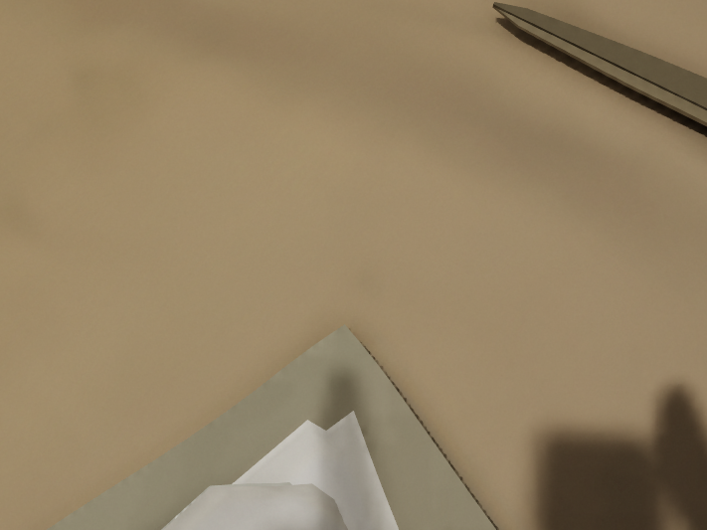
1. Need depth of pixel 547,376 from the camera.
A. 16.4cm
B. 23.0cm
B
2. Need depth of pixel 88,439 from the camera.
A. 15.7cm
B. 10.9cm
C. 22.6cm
C
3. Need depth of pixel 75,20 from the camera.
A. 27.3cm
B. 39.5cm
A
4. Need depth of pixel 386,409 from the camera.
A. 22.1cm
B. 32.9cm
A
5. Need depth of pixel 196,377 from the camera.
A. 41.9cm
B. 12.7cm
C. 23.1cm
C
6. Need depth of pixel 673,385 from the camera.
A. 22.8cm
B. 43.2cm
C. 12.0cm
A
